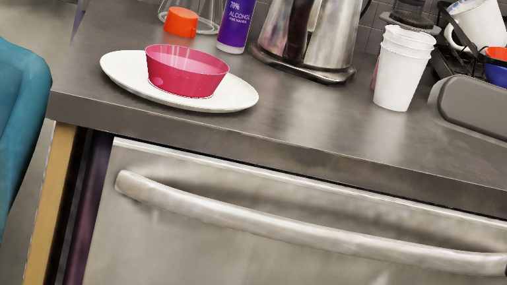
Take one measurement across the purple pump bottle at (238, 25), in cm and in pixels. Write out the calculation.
True span ≈ 4.6 cm
Opposite edges: (221, 21), (249, 28)
Apparent span = √((249 - 221)² + (28 - 21)²) = 29 px
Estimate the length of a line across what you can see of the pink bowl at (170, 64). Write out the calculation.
True span ≈ 10.5 cm
Opposite edges: (146, 62), (221, 81)
Apparent span = √((221 - 146)² + (81 - 62)²) = 77 px
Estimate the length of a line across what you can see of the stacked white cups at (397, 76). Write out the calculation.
True span ≈ 9.1 cm
Opposite edges: (389, 109), (404, 54)
Apparent span = √((404 - 389)² + (109 - 54)²) = 57 px
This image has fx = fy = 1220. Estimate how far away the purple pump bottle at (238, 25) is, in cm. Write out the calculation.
Distance from the camera = focal length · true span / apparent span = 1220 · 4.6 / 29 = 193.5 cm
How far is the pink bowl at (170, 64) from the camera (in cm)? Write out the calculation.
Distance from the camera = focal length · true span / apparent span = 1220 · 10.5 / 77 = 166.4 cm
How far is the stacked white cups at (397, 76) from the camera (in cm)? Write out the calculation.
Distance from the camera = focal length · true span / apparent span = 1220 · 9.1 / 57 = 194.8 cm
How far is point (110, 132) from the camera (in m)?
1.597
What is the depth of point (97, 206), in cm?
169.7
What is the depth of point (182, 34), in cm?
198.7
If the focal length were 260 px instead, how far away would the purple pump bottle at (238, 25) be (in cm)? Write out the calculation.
Distance from the camera = focal length · true span / apparent span = 260 · 4.6 / 29 = 41.2 cm
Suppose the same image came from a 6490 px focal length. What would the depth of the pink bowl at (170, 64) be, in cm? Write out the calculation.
Distance from the camera = focal length · true span / apparent span = 6490 · 10.5 / 77 = 885.0 cm
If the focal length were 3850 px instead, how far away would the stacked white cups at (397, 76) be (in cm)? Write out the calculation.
Distance from the camera = focal length · true span / apparent span = 3850 · 9.1 / 57 = 614.6 cm
